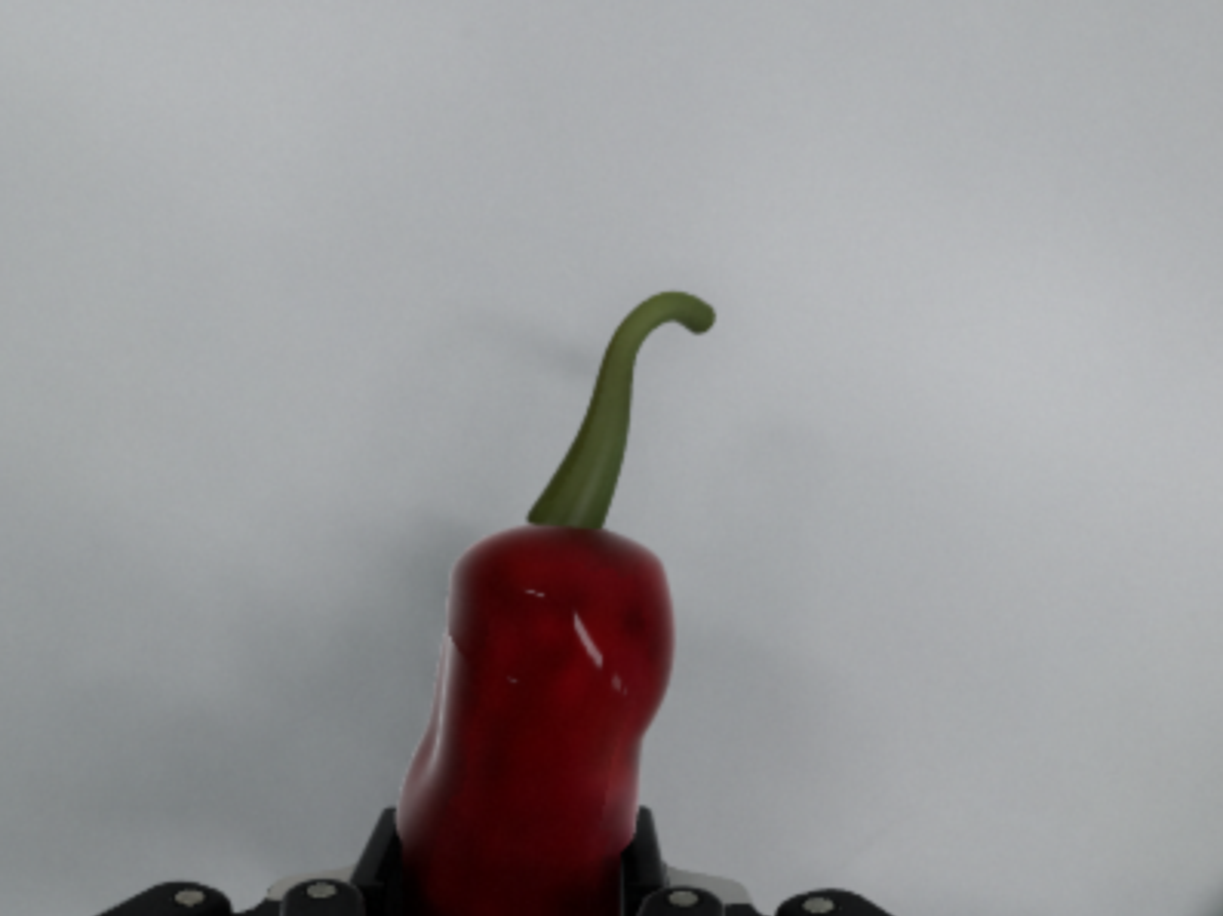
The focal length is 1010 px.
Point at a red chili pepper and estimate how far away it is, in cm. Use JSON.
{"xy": [517, 696], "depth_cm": 14.2}
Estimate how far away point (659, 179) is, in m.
0.224
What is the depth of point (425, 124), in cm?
22.3
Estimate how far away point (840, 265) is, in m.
0.224
